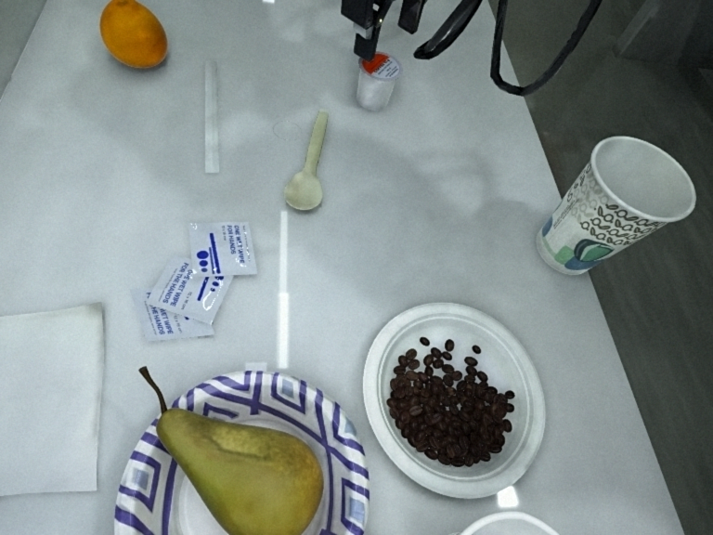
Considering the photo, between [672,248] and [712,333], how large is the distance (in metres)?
0.35

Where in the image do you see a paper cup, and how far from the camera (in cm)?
(589, 212), 37.0 cm

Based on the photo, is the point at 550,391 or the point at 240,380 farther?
the point at 550,391

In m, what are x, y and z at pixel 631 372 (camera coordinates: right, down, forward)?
(0.870, 0.333, 1.392)

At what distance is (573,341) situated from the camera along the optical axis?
0.41 m

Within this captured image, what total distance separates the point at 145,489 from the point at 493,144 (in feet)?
1.56

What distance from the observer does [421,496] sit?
32.0 cm

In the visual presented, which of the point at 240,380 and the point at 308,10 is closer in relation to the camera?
the point at 240,380

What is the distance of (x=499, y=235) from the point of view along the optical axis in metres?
0.45

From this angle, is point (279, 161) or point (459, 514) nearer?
point (459, 514)

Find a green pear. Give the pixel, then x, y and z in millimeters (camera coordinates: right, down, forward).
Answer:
(258,469), at (-56, 116, 253)

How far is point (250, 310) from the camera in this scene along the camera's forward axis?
36.8 centimetres

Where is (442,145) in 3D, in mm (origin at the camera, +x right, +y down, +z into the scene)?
(98, -140, 504)

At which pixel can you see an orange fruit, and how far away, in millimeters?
(120, 34), 439 millimeters

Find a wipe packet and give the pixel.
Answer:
(200, 294)

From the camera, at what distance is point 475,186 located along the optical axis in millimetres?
481

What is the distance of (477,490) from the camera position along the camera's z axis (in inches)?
12.34

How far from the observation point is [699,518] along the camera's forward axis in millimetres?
1203

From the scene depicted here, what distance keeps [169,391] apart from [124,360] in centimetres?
4.2

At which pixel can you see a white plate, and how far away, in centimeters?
[461, 320], 38.4 centimeters

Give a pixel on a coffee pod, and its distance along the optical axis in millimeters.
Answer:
(382,78), 471 millimeters

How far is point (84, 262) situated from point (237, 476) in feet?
0.75

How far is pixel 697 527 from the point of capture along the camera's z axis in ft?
3.91
